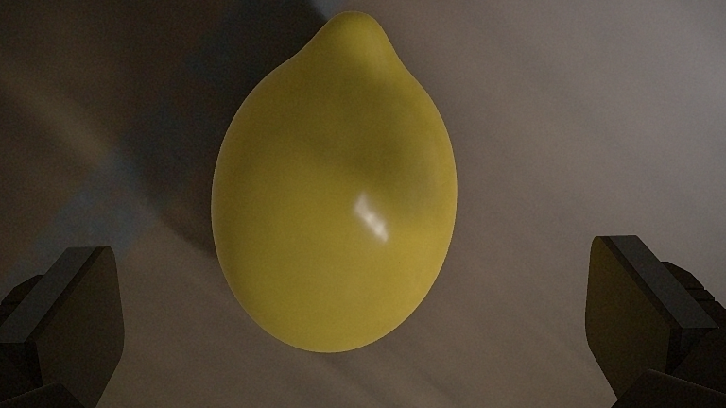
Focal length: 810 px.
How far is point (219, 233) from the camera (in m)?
0.195
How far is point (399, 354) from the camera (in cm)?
26.0
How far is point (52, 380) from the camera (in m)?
0.114
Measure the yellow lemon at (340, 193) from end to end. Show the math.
Actual size ≈ 6.6 cm
Edges: (231, 290), (436, 108)
Size in pixels = √((436 − 231)² + (290 − 108)²) = 274 px
